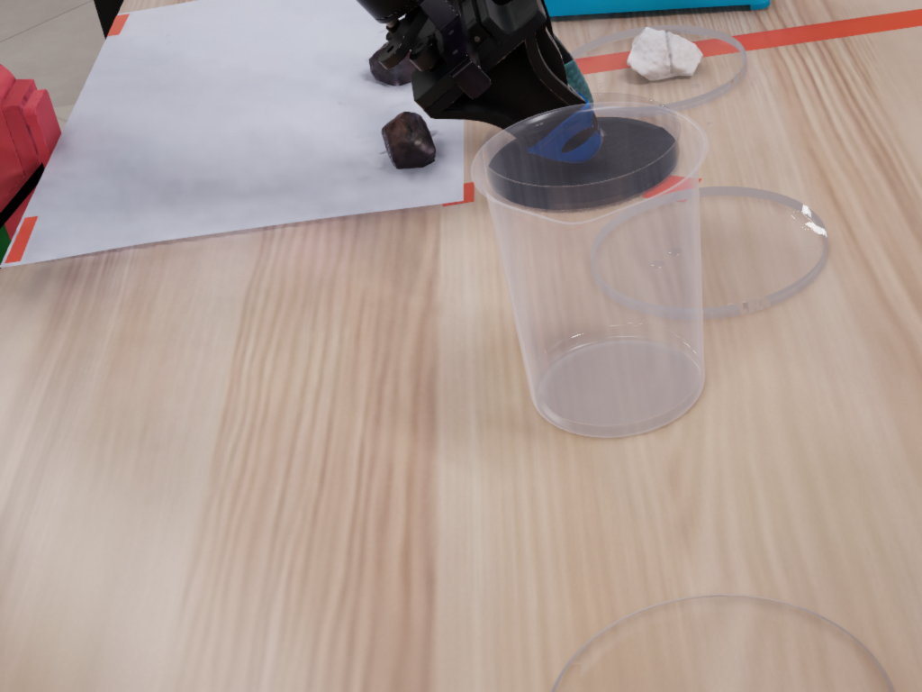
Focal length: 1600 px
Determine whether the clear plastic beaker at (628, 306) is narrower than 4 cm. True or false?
false
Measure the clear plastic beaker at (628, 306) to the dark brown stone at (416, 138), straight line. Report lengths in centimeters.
approximately 23.9 cm
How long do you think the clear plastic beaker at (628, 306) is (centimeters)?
approximately 11.4 cm
